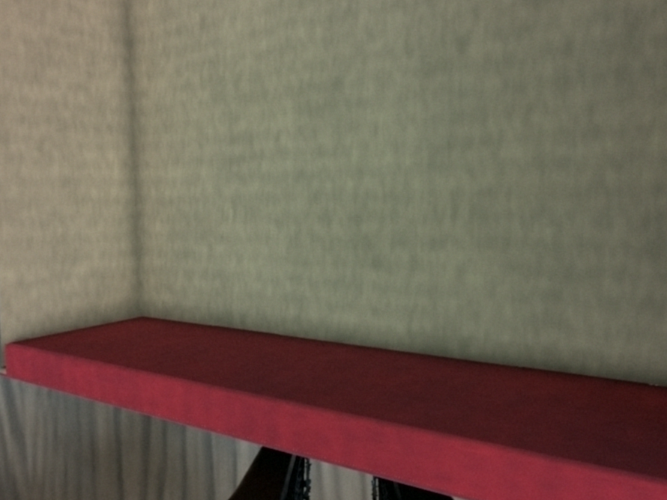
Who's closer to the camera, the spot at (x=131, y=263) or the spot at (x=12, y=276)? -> The spot at (x=12, y=276).
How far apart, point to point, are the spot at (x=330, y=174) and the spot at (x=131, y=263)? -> Approximately 7.3 cm.
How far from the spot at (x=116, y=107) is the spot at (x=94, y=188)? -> 2.4 cm
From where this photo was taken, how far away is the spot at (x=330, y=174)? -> Looks like 13.9 cm.
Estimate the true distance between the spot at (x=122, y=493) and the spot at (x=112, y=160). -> Somewhere around 11.2 cm.
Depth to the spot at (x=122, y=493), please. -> 20.6 cm, roughly.
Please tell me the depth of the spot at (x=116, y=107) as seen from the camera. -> It's about 17.2 cm away.
